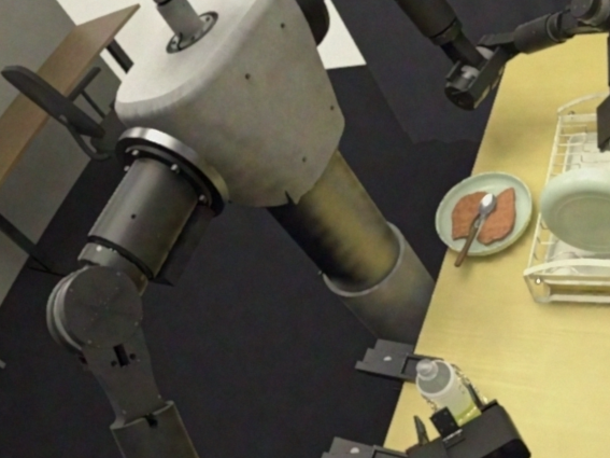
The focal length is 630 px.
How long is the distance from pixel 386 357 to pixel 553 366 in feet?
1.057

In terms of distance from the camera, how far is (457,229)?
1.251m

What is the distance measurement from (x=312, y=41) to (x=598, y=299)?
0.648 meters

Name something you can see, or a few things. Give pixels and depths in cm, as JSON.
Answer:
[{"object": "light green plate", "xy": [565, 207], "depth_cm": 94.9}]

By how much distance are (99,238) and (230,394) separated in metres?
1.661

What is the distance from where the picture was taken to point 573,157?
121.2cm

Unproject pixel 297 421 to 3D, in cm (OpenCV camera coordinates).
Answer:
(-4.2, 65.9, 210.2)

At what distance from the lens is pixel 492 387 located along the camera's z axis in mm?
1027

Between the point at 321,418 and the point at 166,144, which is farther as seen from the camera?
the point at 321,418

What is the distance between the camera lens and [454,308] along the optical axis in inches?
45.83

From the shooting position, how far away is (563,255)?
3.584 feet

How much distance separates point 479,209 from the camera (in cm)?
124.7

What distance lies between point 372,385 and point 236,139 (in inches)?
54.97

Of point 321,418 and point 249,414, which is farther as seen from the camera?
point 249,414

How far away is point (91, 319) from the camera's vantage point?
0.673m

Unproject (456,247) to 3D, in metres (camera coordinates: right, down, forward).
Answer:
(0.304, 0.038, 1.234)

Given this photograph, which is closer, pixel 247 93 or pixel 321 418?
pixel 247 93

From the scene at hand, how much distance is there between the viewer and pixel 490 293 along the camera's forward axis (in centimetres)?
114.2
